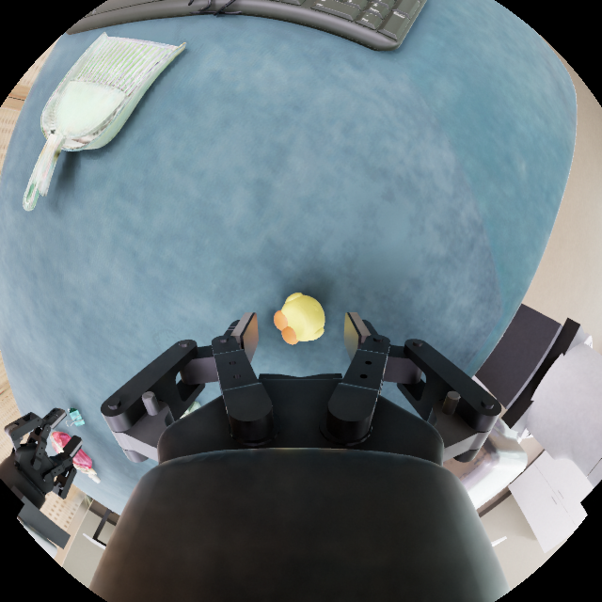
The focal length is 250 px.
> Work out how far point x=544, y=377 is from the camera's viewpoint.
19.5 cm.
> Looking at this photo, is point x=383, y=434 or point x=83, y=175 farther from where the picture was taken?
Point x=83, y=175.
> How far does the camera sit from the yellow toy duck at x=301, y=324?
16.1 cm.
